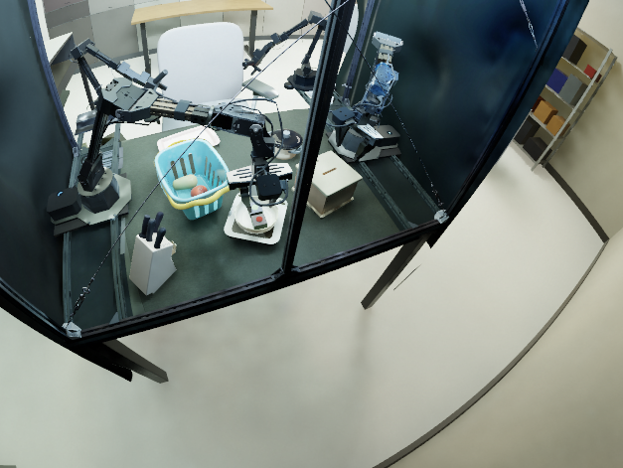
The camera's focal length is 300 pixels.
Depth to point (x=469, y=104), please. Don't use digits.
seven hundred fifty-two millimetres
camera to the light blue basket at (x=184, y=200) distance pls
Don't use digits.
seven hundred nine millimetres
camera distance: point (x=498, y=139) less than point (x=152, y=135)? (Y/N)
Y
